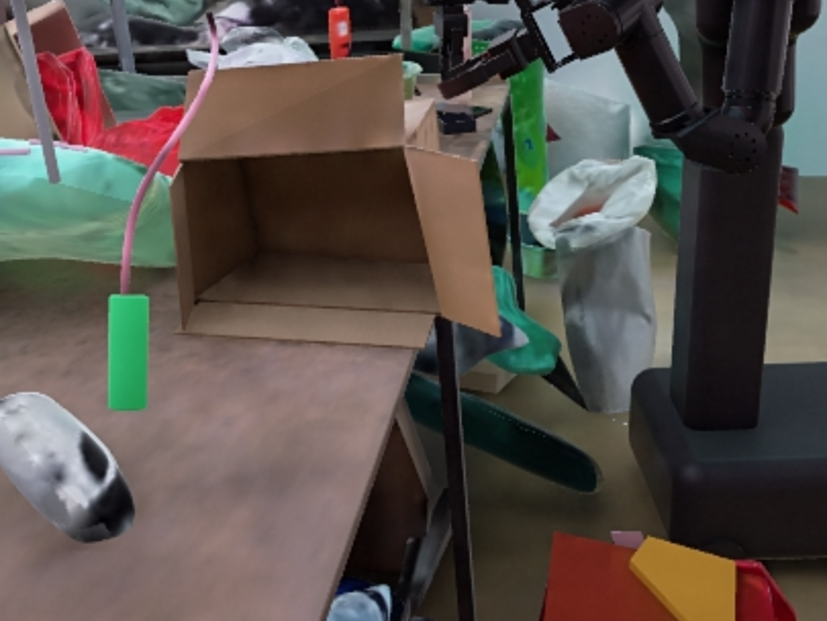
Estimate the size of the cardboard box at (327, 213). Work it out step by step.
Real size ≈ 35.2 cm
Edges: (316, 61), (338, 345)
Size in pixels = √((338 - 316)² + (345 - 61)²) = 285 px
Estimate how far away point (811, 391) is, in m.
2.324
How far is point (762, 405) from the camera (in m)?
2.274
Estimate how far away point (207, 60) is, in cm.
289.9
